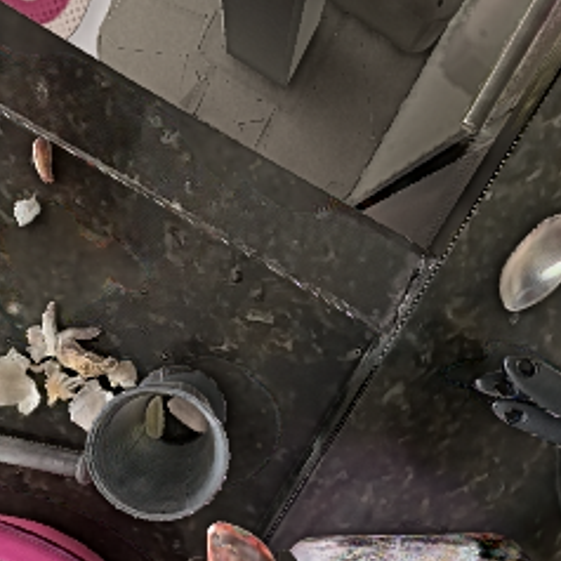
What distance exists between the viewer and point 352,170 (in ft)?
3.14

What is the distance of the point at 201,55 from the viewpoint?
942mm

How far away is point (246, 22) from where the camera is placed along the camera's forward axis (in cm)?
79.9

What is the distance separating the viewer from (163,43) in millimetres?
934

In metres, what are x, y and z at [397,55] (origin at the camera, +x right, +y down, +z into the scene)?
(0.190, -0.354, 0.963)

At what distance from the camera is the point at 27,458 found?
11.72 inches

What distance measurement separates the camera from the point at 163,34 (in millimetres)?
934

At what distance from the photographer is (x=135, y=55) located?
0.93m

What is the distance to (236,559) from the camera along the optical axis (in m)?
0.09

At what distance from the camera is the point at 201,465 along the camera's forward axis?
0.901 ft
